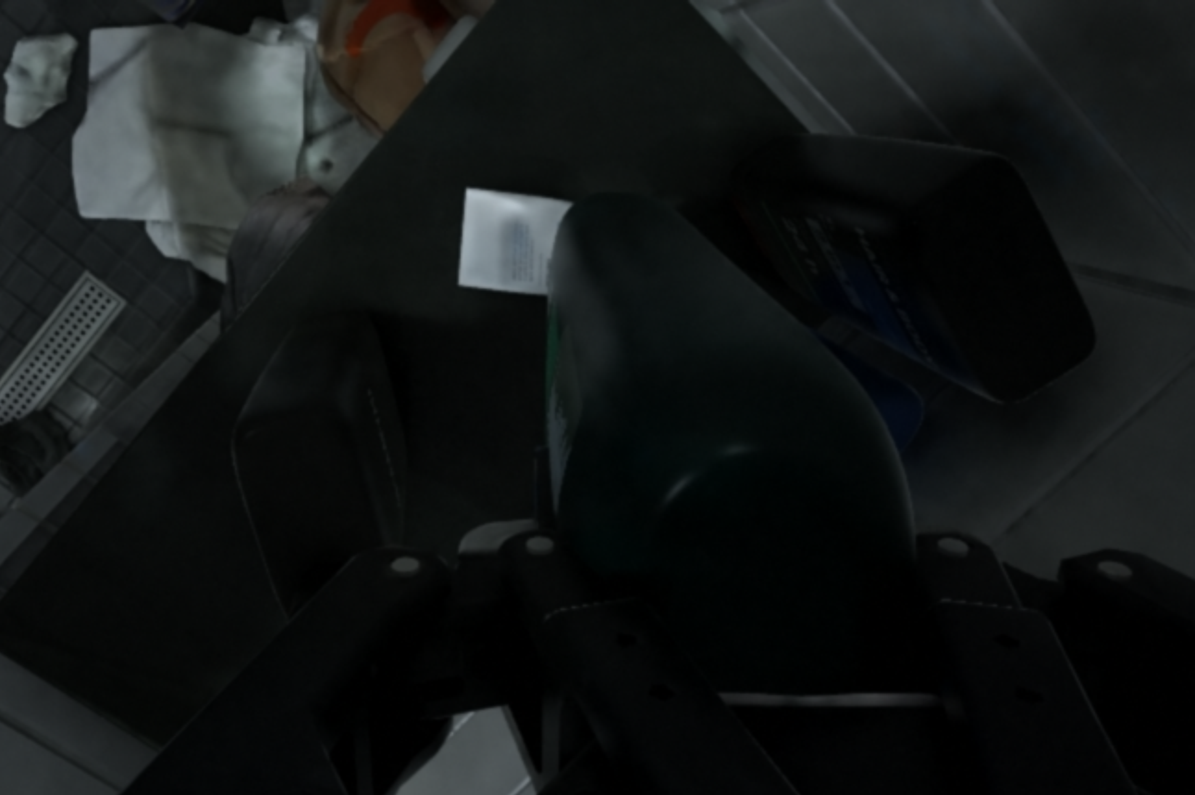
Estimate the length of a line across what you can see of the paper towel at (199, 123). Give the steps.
Physical span ≈ 29.2 cm
Edges: (85, 115), (303, 132)
Span in the image = √((303 - 85)² + (132 - 115)²) = 219 px
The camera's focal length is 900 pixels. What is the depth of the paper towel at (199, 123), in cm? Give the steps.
Distance from the camera = focal length × physical span / span in the image = 900 × 29.2 / 219 = 120.0 cm
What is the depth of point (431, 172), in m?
0.395
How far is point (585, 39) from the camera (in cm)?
38.2
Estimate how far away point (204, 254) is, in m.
1.282
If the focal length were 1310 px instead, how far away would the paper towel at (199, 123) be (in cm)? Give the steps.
Distance from the camera = focal length × physical span / span in the image = 1310 × 29.2 / 219 = 174.7 cm
